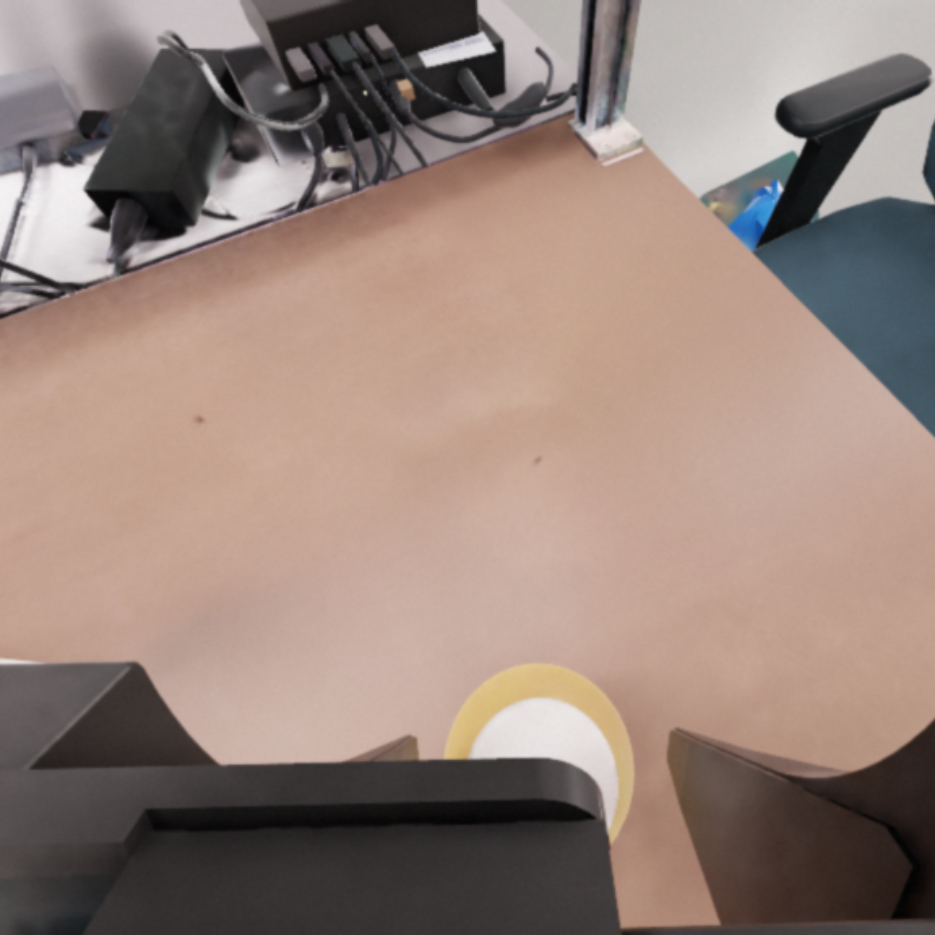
Relative to where the gripper currently aims, the point at (461, 297) lies 5 cm to the left and 9 cm up.
Relative to where the gripper currently aims, the point at (513, 349) lies 1 cm to the left and 5 cm up.
Aligning the TCP with the point at (393, 504) requires a shift to the left.
